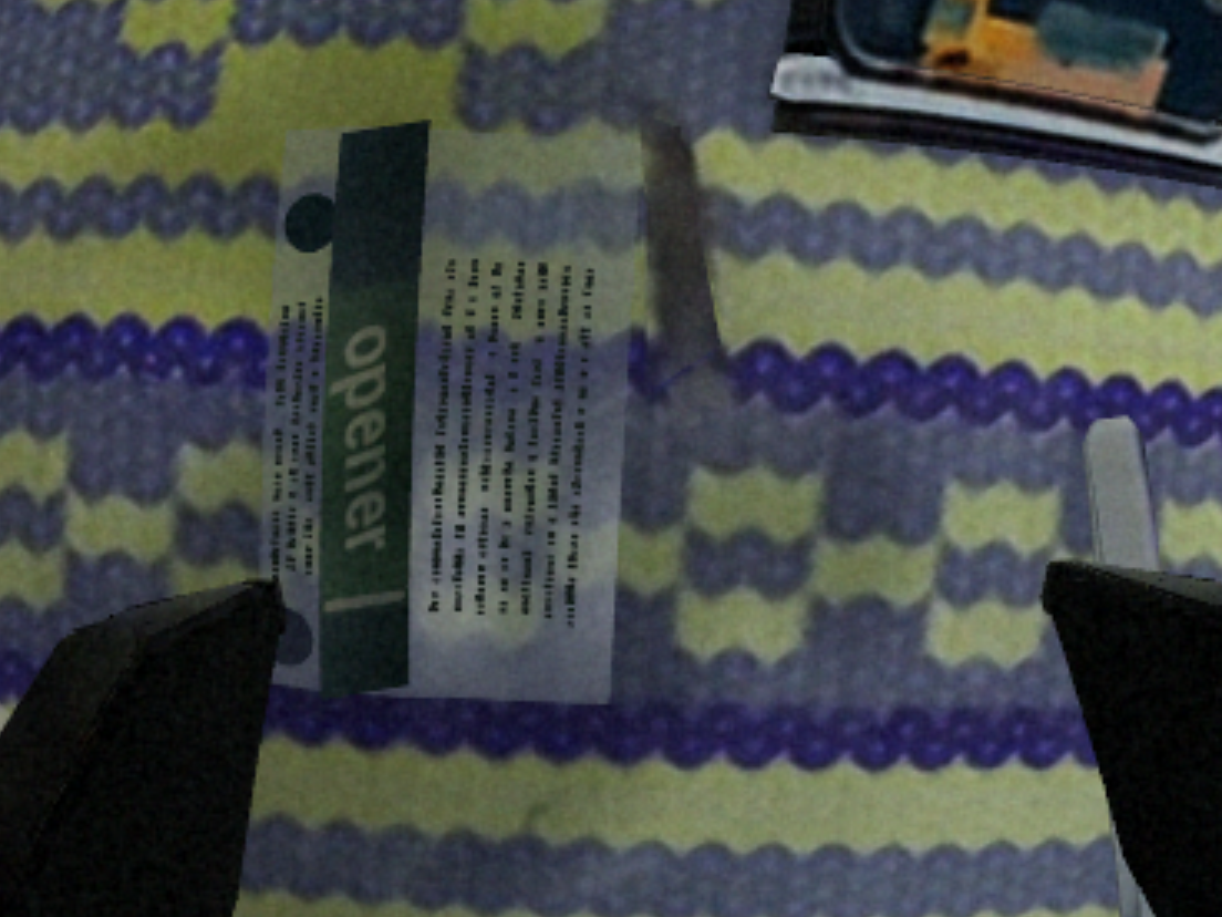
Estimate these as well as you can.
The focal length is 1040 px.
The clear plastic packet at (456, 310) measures 5 cm across.
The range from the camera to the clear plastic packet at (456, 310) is 15 cm.
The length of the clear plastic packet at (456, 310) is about 9 cm.
